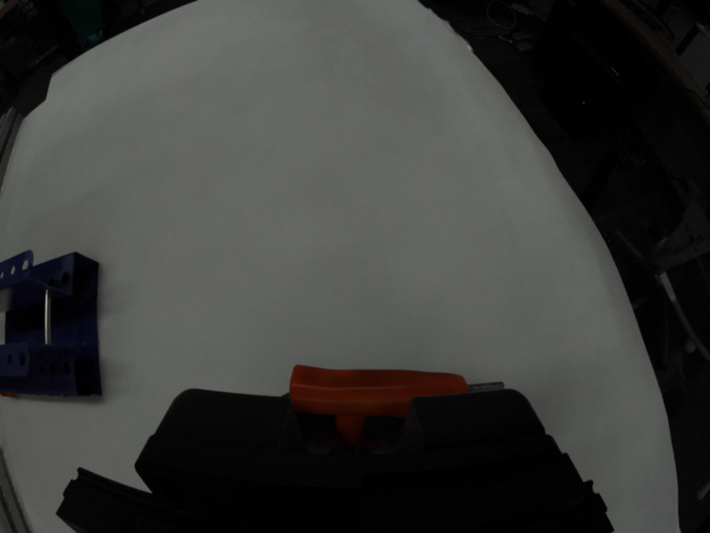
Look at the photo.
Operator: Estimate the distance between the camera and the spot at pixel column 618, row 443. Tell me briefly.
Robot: 15.3 cm from the camera.
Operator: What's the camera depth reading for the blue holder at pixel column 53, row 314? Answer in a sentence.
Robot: It's roughly 22.3 cm from the lens.
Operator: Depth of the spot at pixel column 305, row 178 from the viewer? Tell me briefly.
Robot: Roughly 25.3 cm from the viewpoint.
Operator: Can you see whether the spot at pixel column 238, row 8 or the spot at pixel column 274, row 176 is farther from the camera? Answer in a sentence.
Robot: My answer is the spot at pixel column 238, row 8.
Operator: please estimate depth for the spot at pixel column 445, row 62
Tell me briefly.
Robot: Somewhere near 27.0 cm.
